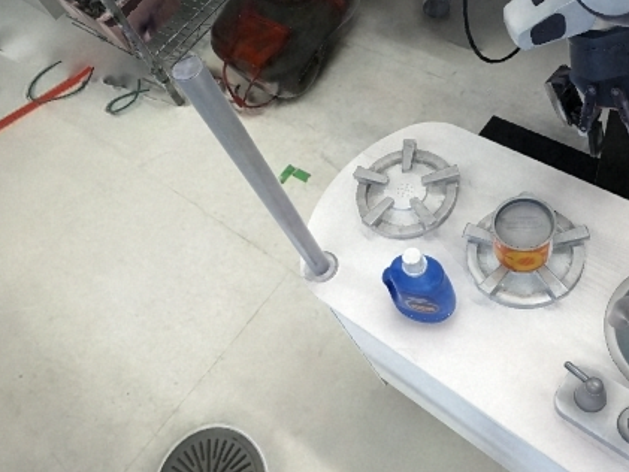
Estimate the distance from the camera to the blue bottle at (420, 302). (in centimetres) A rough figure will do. 60 cm.
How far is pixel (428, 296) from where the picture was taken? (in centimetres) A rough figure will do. 59 cm.
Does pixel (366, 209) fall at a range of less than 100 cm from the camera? Yes.
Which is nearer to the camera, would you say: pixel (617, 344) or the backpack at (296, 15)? Pixel (617, 344).
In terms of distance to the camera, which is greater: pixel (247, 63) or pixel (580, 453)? Pixel (247, 63).
